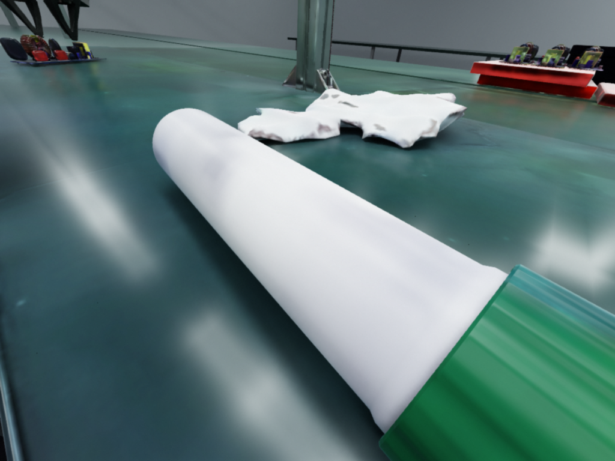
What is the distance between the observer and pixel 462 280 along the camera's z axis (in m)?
0.045

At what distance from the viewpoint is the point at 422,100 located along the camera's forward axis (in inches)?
10.06

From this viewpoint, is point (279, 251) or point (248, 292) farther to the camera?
point (248, 292)

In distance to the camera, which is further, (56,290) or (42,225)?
(42,225)

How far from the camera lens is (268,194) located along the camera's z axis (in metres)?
0.071

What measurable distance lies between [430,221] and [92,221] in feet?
0.577

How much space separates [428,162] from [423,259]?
0.184m

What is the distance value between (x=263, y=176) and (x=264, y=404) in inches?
2.52

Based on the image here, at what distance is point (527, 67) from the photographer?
53.4 centimetres

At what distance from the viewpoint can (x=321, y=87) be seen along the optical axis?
0.405m

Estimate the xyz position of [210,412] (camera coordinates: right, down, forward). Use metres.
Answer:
(-0.025, 0.047, 0.064)

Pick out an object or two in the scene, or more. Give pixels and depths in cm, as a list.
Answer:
- white crumpled cloth [367, 115]: 24.7 cm
- circuit board [18, 53]: 47.2 cm

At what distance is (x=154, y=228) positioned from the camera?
0.396ft

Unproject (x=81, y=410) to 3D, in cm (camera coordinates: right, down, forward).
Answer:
(-5.8, 4.6, 6.3)

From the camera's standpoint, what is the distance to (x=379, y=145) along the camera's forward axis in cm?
23.0

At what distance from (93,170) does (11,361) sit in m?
0.133

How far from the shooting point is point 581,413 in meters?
0.028

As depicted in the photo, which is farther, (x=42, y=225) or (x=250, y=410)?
(x=42, y=225)
